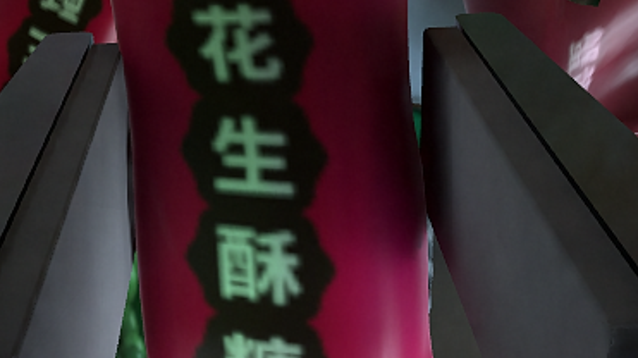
### What distance separates the spot at [190, 329] from the camera? Report lengths in centimetres. Format: JSON
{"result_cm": 8.1}

### I'm wondering how far the spot at [628, 50] is from the spot at [520, 80]. Report lengths in centimetres. Format: JSON
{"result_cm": 6.9}

### Work out how far the spot at [520, 80] is from the camera's viewpoint. Report lengths in centimetres. Format: JSON
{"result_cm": 7.2}

### How far are the spot at [112, 181] and the spot at [190, 329] from each other? Report lengths in centimetres. Format: JSON
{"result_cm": 1.5}

### Any idea how far the spot at [470, 126] is from the spot at [291, 38]? Report lengths in centimetres. Format: JSON
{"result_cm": 1.7}

### Which of the spot at [291, 38] and the spot at [628, 50] is the camera farther from? Format: JSON
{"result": "spot at [628, 50]"}

### Estimate the camera's range to the spot at [112, 181]. Report lengths in centimetres. Format: JSON
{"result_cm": 7.4}

### How far away does the spot at [109, 339] sit from the point where this was shot? Report lengths in centimetres. Format: JSON
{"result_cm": 6.9}

